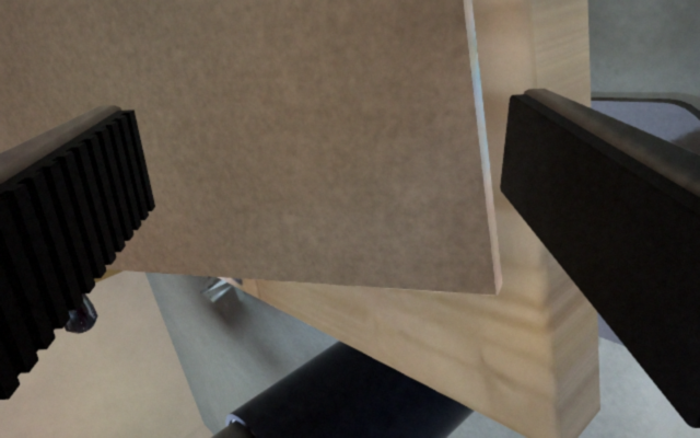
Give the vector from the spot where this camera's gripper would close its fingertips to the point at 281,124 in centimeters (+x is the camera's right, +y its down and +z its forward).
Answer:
(-1.6, -1.1, 4.3)

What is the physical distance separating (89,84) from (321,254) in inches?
4.27

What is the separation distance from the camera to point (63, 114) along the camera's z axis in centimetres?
20.0

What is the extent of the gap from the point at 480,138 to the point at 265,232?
83 millimetres

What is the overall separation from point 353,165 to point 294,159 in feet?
0.07

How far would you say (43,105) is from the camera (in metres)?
0.20

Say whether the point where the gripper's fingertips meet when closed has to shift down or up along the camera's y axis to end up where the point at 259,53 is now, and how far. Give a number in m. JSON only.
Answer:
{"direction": "up", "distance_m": 0.030}

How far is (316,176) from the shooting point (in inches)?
6.16

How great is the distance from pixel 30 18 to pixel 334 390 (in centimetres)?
46.4

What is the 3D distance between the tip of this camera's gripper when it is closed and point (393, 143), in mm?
34

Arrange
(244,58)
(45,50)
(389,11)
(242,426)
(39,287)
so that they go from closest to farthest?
(39,287) < (389,11) < (244,58) < (45,50) < (242,426)

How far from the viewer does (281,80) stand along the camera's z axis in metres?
0.15

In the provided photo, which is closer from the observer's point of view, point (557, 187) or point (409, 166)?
point (557, 187)

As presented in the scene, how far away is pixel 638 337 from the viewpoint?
0.190 ft

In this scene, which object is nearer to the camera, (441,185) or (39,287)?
(39,287)

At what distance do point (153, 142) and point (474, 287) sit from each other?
0.12 m

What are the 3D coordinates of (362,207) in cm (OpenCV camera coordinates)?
(0.4, -0.4, 15.3)

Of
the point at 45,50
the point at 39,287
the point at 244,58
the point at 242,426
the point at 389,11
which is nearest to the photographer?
the point at 39,287

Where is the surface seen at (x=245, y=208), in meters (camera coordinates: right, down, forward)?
(-0.037, -0.004, 0.176)

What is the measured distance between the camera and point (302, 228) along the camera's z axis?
6.60 inches

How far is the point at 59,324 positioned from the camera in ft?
0.22

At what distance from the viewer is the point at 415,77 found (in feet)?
0.42

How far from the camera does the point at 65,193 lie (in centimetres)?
7.0

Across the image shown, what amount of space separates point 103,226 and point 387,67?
0.08m

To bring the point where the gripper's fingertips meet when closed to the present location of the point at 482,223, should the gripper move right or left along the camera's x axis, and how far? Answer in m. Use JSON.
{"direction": "right", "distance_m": 0.042}

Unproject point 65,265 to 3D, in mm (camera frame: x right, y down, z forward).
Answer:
(-39, 6, 69)

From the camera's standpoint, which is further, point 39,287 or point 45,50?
point 45,50
